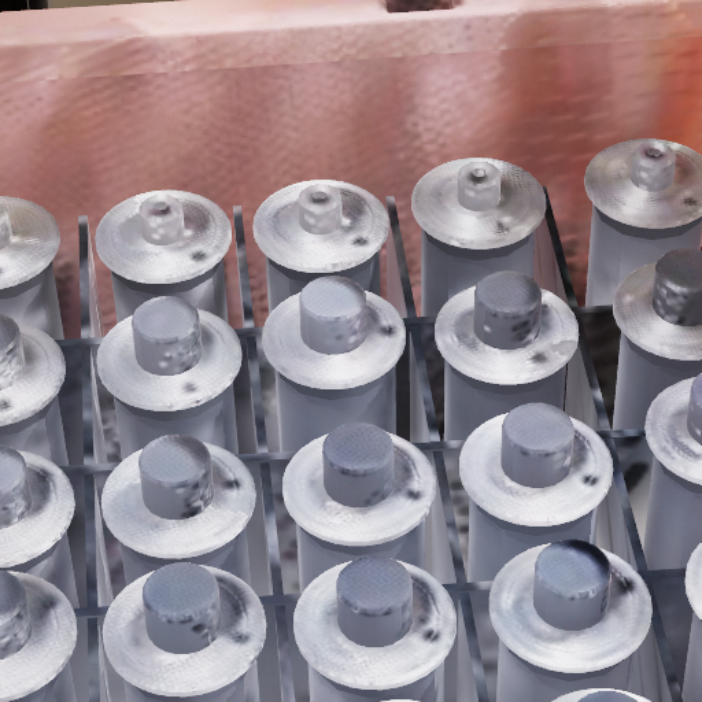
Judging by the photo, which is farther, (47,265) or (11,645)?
(47,265)

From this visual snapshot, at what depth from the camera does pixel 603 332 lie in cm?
52.2

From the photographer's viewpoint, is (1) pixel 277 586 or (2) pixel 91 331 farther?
(2) pixel 91 331

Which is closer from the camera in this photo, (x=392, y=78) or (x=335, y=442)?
(x=335, y=442)

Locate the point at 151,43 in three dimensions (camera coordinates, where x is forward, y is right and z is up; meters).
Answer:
(0.515, -0.048, 0.074)

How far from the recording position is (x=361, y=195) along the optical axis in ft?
1.72

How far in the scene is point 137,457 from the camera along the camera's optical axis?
0.47 metres

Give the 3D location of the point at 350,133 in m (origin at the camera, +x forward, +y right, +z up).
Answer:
(0.538, 0.000, 0.054)

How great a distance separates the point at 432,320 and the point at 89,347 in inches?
3.23

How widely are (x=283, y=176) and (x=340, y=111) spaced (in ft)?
0.08

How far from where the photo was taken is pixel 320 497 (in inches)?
17.92

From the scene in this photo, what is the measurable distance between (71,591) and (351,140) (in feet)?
0.46

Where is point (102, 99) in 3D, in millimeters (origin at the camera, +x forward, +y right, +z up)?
(525, -61, 61)

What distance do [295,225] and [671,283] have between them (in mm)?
93

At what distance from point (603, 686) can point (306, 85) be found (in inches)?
6.86

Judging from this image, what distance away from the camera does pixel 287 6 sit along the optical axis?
521mm

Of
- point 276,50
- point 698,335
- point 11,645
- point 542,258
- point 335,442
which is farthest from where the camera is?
point 542,258

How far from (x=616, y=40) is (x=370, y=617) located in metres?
0.18

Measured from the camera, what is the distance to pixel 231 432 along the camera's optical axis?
19.58 inches

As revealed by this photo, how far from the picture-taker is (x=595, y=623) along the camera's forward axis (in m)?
0.43

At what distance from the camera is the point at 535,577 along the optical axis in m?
0.43

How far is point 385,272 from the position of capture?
1.870ft

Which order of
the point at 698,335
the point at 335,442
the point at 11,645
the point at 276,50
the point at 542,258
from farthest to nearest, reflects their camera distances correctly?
the point at 542,258
the point at 276,50
the point at 698,335
the point at 335,442
the point at 11,645
